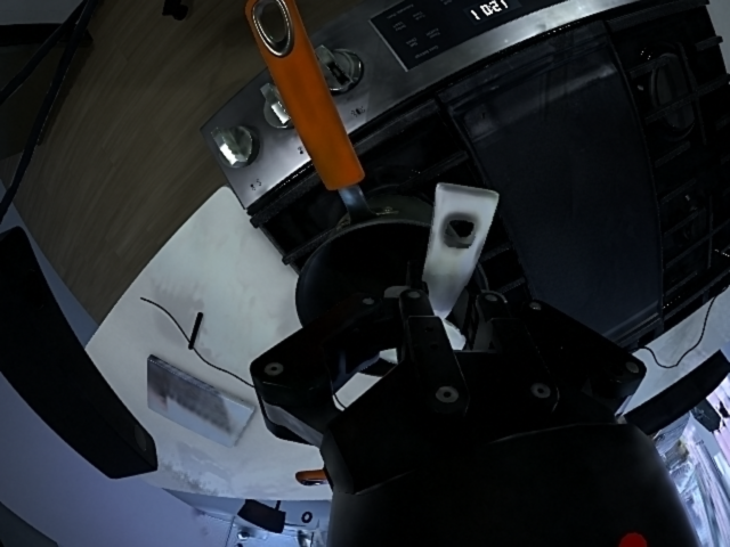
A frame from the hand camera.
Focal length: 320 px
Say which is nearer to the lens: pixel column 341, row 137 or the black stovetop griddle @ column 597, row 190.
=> Pixel column 341, row 137 is nearer the lens.
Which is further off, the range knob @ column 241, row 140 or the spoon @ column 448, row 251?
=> Probably the range knob.
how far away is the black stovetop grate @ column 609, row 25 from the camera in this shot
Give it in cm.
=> Around 19.6 cm.
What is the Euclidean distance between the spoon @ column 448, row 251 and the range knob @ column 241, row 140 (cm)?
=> About 30.8 cm, straight-line.
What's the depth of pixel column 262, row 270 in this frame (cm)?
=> It's roughly 43.0 cm from the lens.
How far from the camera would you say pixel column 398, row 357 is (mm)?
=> About 123 mm from the camera.
